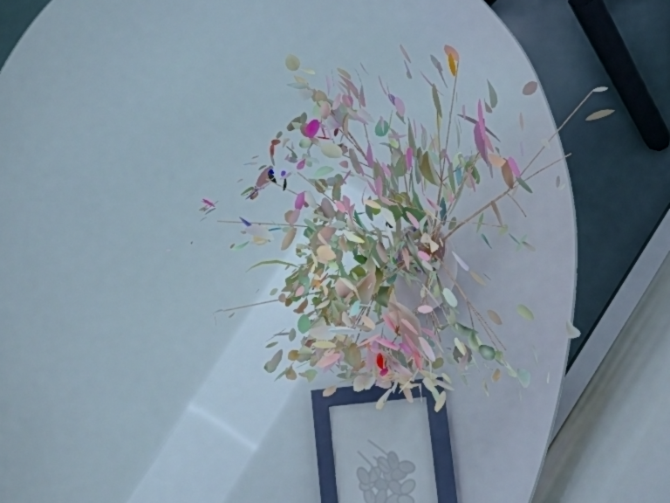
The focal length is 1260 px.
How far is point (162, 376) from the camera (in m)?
1.107
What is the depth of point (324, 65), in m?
1.172
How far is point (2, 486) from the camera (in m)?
1.089
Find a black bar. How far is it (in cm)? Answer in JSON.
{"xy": [614, 65], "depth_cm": 180.3}
